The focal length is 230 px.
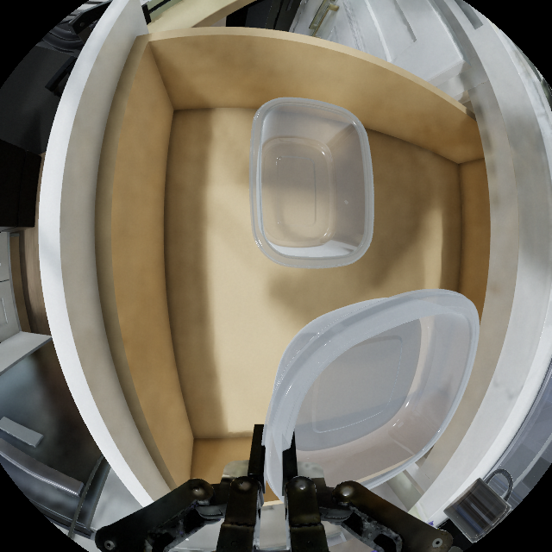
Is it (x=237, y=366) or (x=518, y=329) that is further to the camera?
(x=237, y=366)

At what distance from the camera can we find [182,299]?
0.235m

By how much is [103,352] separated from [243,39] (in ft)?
0.786

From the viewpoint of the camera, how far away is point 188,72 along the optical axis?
0.139 metres

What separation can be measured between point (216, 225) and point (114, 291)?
137mm

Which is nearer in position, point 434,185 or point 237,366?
point 237,366

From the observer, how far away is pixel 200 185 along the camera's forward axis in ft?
0.726

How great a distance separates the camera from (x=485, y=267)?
0.863 ft

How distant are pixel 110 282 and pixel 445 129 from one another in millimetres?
382

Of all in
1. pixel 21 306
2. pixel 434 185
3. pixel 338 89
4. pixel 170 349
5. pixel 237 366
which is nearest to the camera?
pixel 338 89

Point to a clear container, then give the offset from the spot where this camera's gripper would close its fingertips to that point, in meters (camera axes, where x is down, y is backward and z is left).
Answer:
[404,366], offset (-0.015, -0.057, -0.113)

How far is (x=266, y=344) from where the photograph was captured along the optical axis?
262mm

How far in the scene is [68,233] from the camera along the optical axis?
0.080m

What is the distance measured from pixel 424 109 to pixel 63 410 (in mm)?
887

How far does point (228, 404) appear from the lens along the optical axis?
0.870 ft

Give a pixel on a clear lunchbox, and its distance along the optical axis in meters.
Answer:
[287, 203], 0.239 meters

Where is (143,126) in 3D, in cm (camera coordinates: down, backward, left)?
(-11.6, -13.1, 10.3)

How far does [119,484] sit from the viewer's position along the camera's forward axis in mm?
208

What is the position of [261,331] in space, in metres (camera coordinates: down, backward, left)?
(0.064, -0.258, 0.016)
